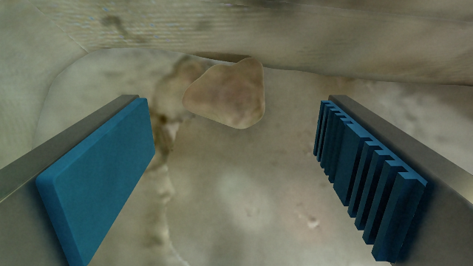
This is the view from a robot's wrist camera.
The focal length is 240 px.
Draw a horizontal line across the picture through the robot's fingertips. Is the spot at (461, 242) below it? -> Yes.
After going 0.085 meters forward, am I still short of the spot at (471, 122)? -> no
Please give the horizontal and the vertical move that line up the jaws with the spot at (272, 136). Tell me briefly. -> Shift it 0.023 meters to the right and 0.031 meters down.
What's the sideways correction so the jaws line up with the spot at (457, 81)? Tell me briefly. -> Should be 0.127 meters to the right.
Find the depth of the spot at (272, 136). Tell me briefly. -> 0.152 meters or so.
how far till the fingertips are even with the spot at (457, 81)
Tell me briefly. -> 0.060 meters ahead.
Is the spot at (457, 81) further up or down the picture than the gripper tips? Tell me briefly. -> The spot at (457, 81) is further up in the picture.
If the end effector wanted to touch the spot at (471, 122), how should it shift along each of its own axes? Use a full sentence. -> Move the gripper 0.133 meters to the right, 0.018 meters down and 0.047 meters forward.
